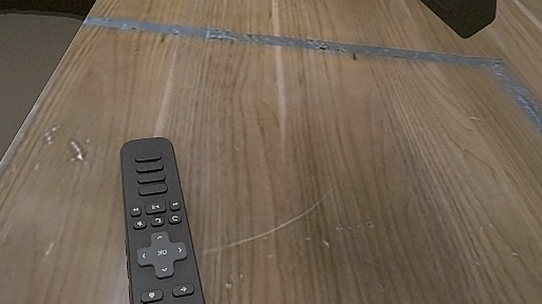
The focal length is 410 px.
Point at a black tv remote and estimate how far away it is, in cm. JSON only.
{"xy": [155, 185], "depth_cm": 27.9}
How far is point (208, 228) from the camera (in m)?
0.281
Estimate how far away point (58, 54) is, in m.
1.867
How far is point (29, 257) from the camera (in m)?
0.257
